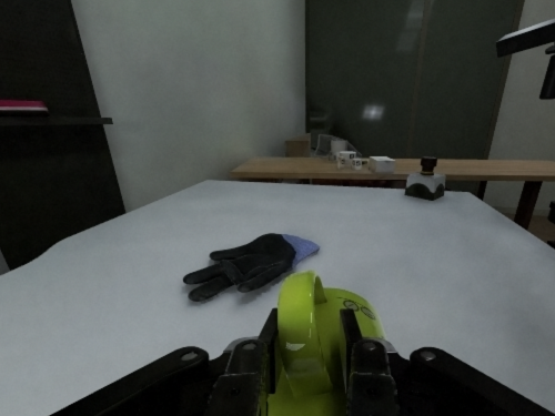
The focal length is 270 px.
Estimate depth: the stop button @ (419, 185). No need to be exact.
~66 centimetres
Quick one: depth of the board eraser @ (24, 112)? No need to be exact.
~70 centimetres
Is the camera more than 50 centimetres away from the spot at (3, 332)?
no
